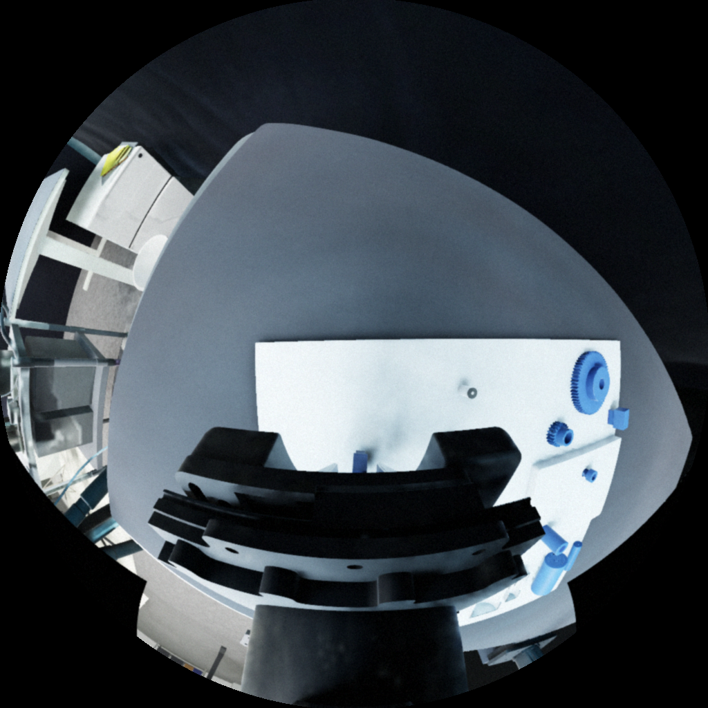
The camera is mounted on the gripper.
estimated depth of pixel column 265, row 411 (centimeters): 17.2
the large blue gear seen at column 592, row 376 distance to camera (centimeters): 14.9
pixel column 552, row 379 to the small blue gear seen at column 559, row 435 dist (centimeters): 5.0
